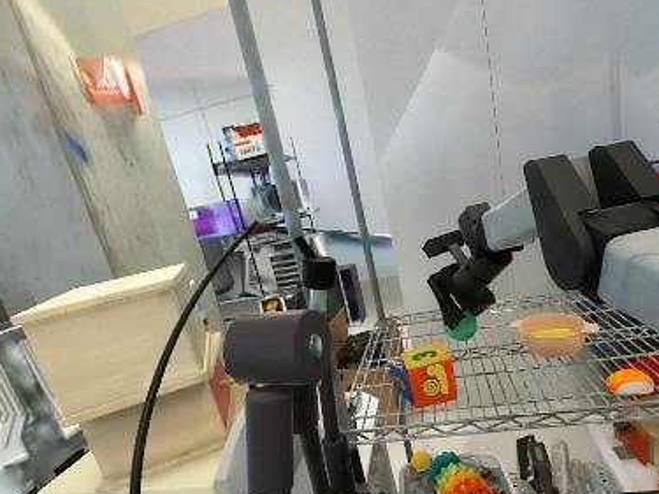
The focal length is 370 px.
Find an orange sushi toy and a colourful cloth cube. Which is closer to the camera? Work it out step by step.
Orange sushi toy: pixel (633, 384), depth ~ 55.9 cm
Colourful cloth cube: pixel (422, 378), depth ~ 62.3 cm
Comparison: 55.9 < 62.3
Closer to the camera: orange sushi toy
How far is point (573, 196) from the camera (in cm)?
30.6
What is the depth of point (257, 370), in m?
0.168
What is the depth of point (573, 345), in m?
0.674
